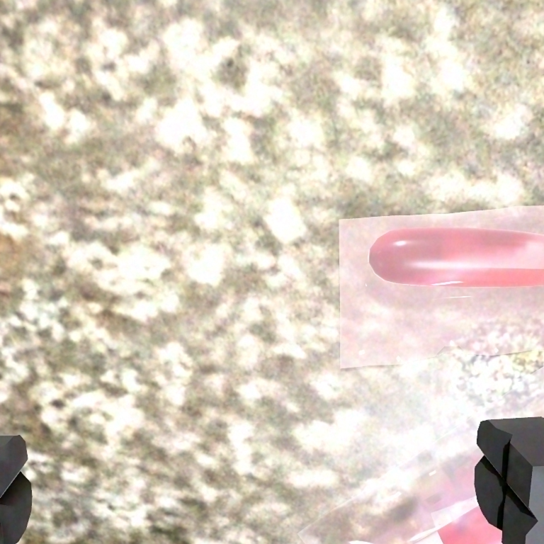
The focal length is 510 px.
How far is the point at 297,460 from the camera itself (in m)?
0.192

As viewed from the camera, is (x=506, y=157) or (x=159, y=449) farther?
(x=159, y=449)

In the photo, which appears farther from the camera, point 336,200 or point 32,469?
point 32,469

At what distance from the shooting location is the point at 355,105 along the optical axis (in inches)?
6.43

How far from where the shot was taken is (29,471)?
19.1cm

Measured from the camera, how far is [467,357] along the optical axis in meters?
0.183

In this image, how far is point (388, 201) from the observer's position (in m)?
0.170

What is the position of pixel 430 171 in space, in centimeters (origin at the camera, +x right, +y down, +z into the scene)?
(5.2, -3.3, 16.8)

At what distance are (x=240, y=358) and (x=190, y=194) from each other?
0.196 ft

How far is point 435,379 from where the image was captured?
18.5cm

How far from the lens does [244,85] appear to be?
0.162m

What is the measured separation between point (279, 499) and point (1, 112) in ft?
0.546

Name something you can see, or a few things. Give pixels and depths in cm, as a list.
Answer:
- filled bag (448,300): 15.7 cm

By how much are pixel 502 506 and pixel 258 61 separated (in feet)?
0.445

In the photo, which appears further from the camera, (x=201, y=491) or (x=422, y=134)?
(x=201, y=491)

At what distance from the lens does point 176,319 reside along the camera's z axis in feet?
0.586

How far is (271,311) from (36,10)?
0.393 ft

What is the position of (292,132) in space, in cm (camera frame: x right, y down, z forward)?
(0.7, -4.5, 16.5)
